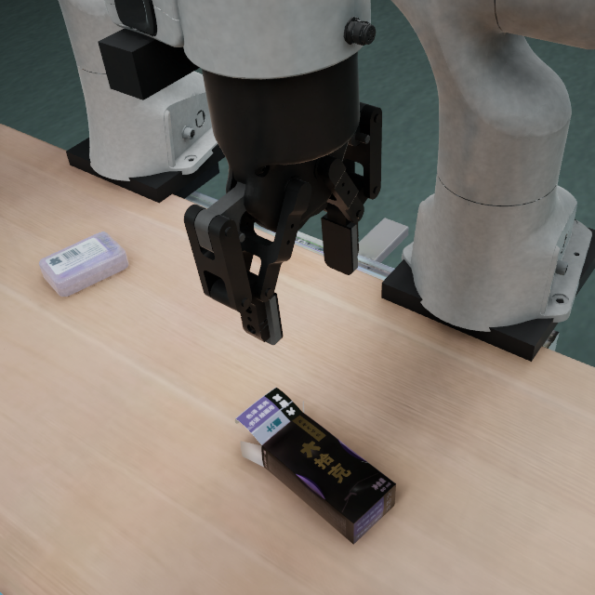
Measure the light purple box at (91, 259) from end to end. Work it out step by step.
Physical span ≈ 9.1 cm
Opposite edges: (46, 281), (121, 246)
Apparent span = √((121 - 46)² + (281 - 246)²) = 83 px
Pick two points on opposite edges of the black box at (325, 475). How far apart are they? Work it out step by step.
Physical span ≈ 14.7 cm
Opposite edges: (249, 407), (377, 521)
Apparent span = √((377 - 249)² + (521 - 407)²) = 171 px
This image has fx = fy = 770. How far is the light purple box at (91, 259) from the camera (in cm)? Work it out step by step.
Distance from the camera = focal length · physical span / apparent span = 770 · 9.1 / 83 = 84.4 cm
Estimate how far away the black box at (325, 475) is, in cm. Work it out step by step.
Distance from the camera = focal length · physical span / apparent span = 770 · 14.7 / 171 = 66.2 cm
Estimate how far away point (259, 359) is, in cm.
77.4
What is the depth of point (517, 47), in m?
0.653
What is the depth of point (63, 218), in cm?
97.2
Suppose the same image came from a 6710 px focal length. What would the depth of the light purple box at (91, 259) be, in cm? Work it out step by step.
Distance from the camera = focal length · physical span / apparent span = 6710 · 9.1 / 83 = 735.7 cm
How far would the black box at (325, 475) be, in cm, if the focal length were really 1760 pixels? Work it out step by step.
Distance from the camera = focal length · physical span / apparent span = 1760 · 14.7 / 171 = 151.3 cm
